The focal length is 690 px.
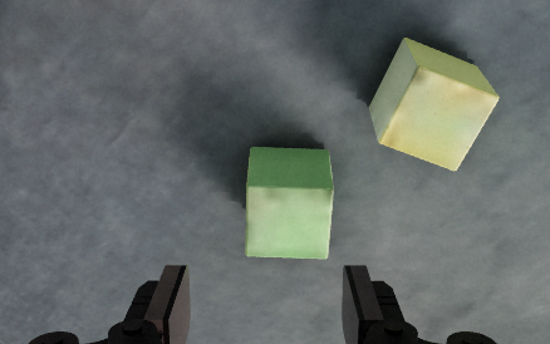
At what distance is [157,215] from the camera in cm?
32.3

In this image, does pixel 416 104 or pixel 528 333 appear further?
pixel 528 333

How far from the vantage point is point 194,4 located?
0.275 metres

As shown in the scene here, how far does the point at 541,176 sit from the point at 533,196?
1.1 cm

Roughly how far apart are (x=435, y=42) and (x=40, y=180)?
185 millimetres

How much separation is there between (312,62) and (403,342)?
0.486 ft

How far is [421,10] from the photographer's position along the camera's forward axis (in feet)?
0.904

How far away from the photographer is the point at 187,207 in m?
0.321

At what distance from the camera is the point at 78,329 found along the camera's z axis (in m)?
0.357

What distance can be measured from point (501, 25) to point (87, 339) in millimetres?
254

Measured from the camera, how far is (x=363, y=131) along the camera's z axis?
30.1cm

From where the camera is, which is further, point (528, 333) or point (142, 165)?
point (528, 333)

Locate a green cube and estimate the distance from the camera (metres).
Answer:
(301, 204), 0.278 metres

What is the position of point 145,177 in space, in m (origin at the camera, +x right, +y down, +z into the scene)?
(-0.059, 0.003, 0.314)

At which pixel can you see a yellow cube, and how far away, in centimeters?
(417, 103), 25.7 centimeters

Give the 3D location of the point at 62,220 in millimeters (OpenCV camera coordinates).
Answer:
(-100, 23, 325)

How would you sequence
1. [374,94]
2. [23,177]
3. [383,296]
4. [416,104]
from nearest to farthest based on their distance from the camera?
[383,296] < [416,104] < [374,94] < [23,177]

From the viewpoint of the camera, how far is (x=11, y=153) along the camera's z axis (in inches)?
12.16

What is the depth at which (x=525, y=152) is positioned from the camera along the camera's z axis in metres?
0.305
